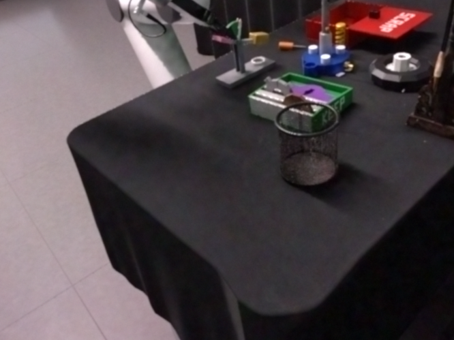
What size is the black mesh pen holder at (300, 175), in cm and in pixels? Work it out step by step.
True span ≈ 12.9 cm
Opposite edges: (307, 101), (307, 189)
Span in pixels = 189 − 101 = 88 px
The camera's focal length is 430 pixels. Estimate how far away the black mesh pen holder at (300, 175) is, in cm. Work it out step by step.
Distance = focal length × true span ÷ span in pixels = 430 × 12.9 ÷ 88 = 63.0 cm
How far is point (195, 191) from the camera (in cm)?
64.2
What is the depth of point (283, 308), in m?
0.463
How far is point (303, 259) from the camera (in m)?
0.513
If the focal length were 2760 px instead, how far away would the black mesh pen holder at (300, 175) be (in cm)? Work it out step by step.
Distance = focal length × true span ÷ span in pixels = 2760 × 12.9 ÷ 88 = 404.6 cm
